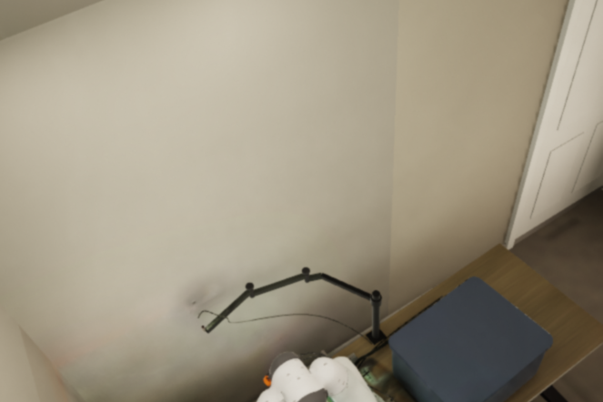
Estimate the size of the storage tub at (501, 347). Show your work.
Physical span ~ 54.1 cm
Edges: (414, 397), (518, 308)
Apparent span = sqrt((518 - 414)**2 + (397 - 308)**2) = 137 px
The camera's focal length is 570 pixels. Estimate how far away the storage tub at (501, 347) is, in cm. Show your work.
Distance from the camera = focal length * physical span / apparent span = 570 * 54.1 / 137 = 225.1 cm
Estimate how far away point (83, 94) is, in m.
1.524
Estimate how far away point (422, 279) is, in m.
3.271
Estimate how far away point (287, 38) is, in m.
1.756
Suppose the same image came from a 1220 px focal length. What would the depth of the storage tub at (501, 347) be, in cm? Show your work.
Distance from the camera = focal length * physical span / apparent span = 1220 * 54.1 / 137 = 481.8 cm
